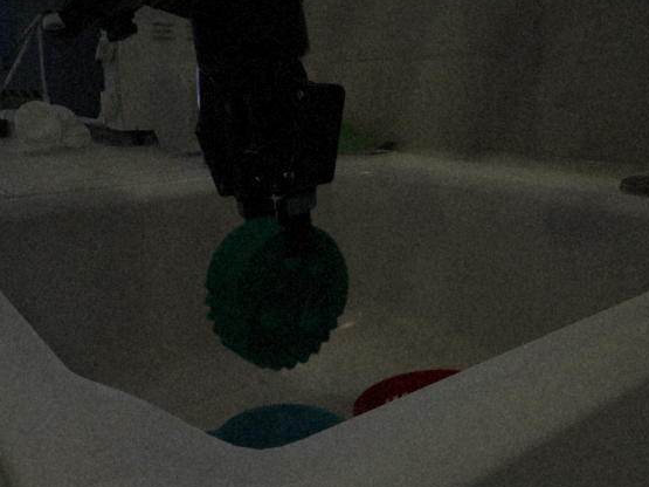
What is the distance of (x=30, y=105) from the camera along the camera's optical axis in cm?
79.0

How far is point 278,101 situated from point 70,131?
597 mm

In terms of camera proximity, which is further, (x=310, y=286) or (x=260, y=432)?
(x=260, y=432)

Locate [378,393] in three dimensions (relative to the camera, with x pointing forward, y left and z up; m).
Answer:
(0.503, -0.043, -0.121)

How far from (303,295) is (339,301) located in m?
0.034

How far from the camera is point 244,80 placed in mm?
394

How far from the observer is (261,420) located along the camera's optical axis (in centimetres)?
44.5

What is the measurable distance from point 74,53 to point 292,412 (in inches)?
30.42

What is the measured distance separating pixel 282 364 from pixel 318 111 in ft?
0.540

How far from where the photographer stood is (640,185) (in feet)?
1.655

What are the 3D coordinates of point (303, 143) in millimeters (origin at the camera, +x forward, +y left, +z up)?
(356, 12, 58)

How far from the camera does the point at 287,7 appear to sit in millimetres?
374

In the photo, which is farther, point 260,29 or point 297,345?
point 297,345

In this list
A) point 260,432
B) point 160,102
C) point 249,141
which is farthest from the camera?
point 160,102

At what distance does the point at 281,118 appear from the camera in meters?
0.378

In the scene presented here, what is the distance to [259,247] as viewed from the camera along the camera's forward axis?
0.377 metres

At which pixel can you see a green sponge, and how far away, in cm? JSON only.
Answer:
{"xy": [278, 323], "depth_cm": 39.7}

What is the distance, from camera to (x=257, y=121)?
378 millimetres
